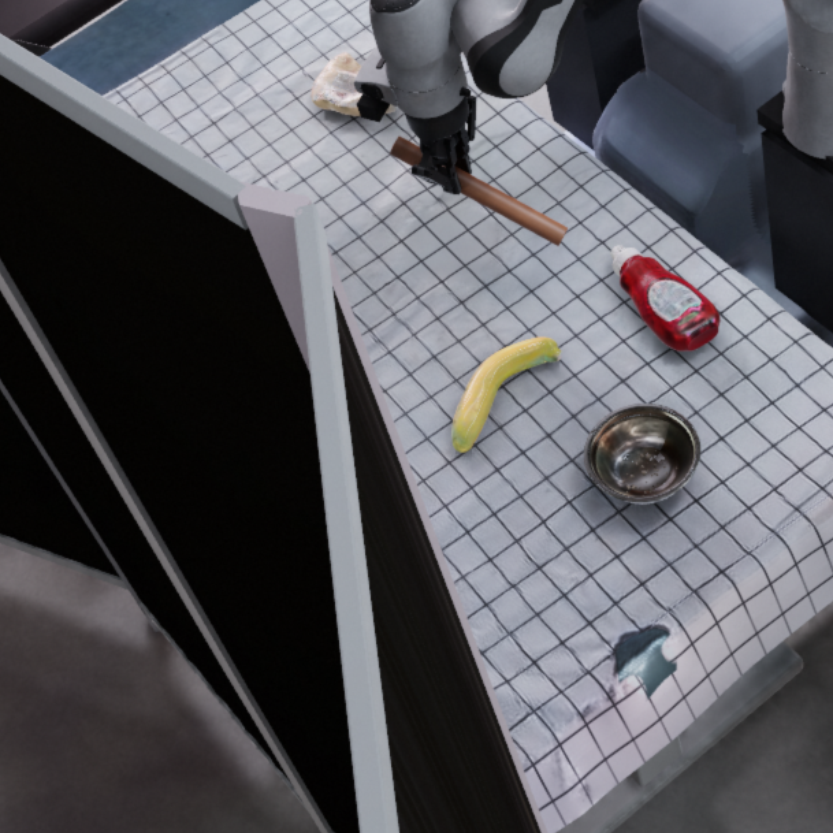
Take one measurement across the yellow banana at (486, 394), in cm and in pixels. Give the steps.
Real span ≈ 16.7 cm
Opposite edges: (451, 430), (545, 336)
Span in pixels = √((545 − 451)² + (430 − 336)²) = 133 px
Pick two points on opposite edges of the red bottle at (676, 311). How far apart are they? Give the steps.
Real span ≈ 14.9 cm
Opposite edges: (626, 261), (708, 343)
Span in pixels = √((708 − 626)² + (343 − 261)²) = 116 px
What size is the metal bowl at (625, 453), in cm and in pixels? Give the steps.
Real span ≈ 13.2 cm
Opposite edges: (584, 454), (699, 454)
Span in pixels = 699 − 584 = 115 px
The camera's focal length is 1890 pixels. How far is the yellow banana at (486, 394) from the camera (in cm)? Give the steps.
Distance from the camera = focal length × real span ÷ span in pixels = 1890 × 16.7 ÷ 133 = 237.3 cm
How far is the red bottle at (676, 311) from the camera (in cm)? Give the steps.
Distance from the camera = focal length × real span ÷ span in pixels = 1890 × 14.9 ÷ 116 = 242.8 cm
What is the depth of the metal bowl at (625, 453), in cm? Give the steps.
Distance from the camera = focal length × real span ÷ span in pixels = 1890 × 13.2 ÷ 115 = 216.9 cm
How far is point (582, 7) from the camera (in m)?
2.712
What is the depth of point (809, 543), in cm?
210.3
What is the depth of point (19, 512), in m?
2.989
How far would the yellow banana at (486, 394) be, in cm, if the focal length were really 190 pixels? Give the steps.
Distance from the camera = focal length × real span ÷ span in pixels = 190 × 16.7 ÷ 133 = 23.9 cm
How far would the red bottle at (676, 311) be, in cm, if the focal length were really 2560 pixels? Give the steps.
Distance from the camera = focal length × real span ÷ span in pixels = 2560 × 14.9 ÷ 116 = 328.8 cm
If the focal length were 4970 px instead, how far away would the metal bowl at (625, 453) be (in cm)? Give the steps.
Distance from the camera = focal length × real span ÷ span in pixels = 4970 × 13.2 ÷ 115 = 570.5 cm
